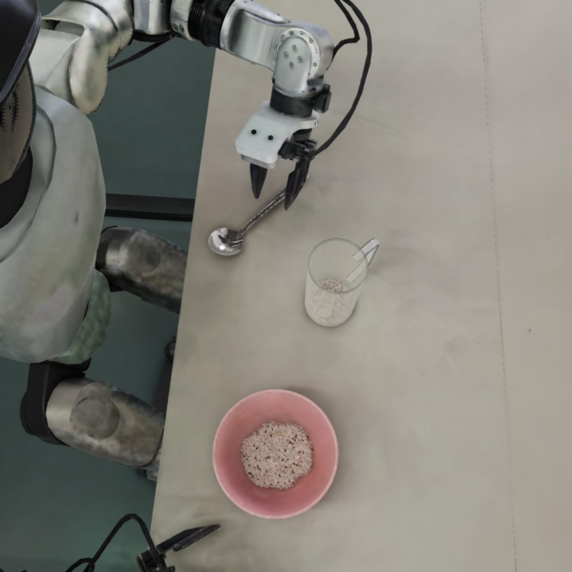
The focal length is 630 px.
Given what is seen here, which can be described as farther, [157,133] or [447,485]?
[157,133]

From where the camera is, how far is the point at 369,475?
71.5 cm

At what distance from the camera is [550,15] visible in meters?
0.953

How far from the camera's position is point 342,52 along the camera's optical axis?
36.40 inches

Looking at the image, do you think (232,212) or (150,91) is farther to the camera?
(150,91)

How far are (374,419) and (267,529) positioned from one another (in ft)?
0.568

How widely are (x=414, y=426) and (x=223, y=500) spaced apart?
9.28 inches

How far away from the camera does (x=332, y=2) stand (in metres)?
0.958

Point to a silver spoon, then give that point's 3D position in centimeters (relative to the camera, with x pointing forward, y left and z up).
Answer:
[218, 238], at (80.8, 8.7, 6.1)

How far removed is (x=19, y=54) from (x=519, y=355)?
640 millimetres

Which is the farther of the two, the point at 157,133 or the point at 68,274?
the point at 157,133

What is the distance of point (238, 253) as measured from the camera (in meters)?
0.809

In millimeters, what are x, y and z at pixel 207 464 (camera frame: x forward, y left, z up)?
(717, 90, -204)

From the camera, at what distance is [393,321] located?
780 mm

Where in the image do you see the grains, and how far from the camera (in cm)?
(288,460), 70.4 cm

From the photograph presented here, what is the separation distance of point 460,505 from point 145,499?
0.924 m

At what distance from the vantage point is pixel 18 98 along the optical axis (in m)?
0.405

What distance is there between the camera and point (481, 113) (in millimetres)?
889

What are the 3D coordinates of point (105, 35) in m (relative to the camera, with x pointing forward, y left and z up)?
(0.596, 0.172, 0.238)

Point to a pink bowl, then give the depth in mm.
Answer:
(302,497), 683 mm

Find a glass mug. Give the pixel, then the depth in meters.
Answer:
(330, 309), 0.710 meters
